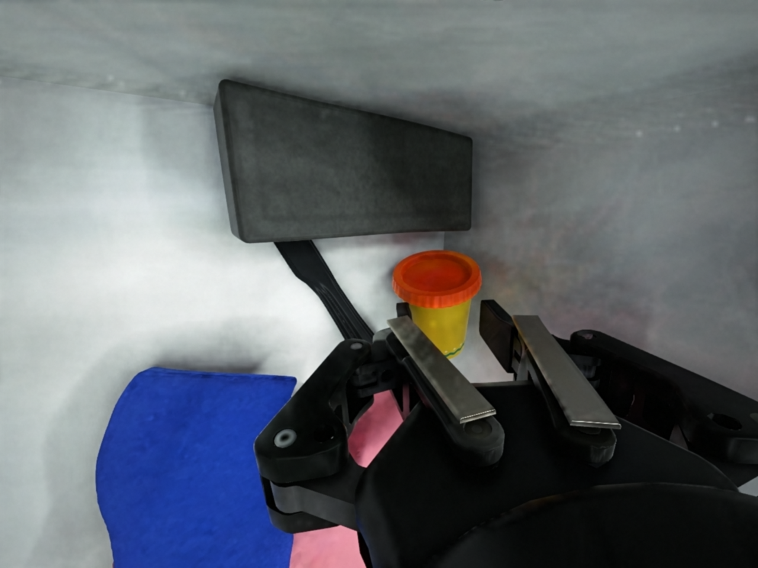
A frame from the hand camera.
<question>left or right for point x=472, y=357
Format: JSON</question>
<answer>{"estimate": "right"}</answer>
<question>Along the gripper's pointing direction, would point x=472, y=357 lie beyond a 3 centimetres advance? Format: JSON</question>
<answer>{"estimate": false}</answer>
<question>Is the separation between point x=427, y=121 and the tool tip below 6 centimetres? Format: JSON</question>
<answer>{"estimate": false}</answer>
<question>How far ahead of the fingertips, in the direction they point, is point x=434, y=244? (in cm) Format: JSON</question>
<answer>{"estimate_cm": 4}</answer>
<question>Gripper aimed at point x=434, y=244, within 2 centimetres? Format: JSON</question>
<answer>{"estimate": false}</answer>
